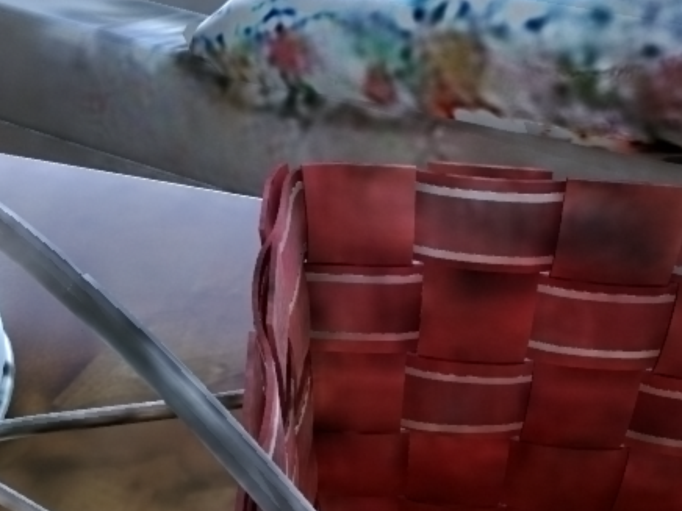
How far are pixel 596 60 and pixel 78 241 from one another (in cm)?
73.6

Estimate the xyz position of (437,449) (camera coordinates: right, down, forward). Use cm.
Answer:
(1.5, 3.1, 15.7)

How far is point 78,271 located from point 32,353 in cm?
15.9

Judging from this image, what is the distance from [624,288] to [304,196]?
4.7 cm

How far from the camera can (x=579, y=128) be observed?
3.199 ft

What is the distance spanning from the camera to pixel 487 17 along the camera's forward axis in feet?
3.093

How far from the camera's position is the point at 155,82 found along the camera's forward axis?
3.585 feet

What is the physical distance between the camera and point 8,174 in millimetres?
300

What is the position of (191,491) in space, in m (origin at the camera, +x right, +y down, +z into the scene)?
(-0.030, 0.048, 0.198)

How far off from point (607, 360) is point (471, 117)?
2.860 feet

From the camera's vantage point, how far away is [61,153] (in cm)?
116.2

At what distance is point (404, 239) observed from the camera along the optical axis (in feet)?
0.457

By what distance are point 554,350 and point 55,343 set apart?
0.131 meters

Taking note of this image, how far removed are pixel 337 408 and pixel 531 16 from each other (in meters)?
0.833

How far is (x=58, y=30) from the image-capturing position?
3.686 feet

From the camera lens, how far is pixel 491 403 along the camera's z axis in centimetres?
15.3

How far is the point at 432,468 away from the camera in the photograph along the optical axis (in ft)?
0.520

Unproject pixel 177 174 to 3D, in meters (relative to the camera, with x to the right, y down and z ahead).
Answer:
(-0.186, -0.092, 1.121)
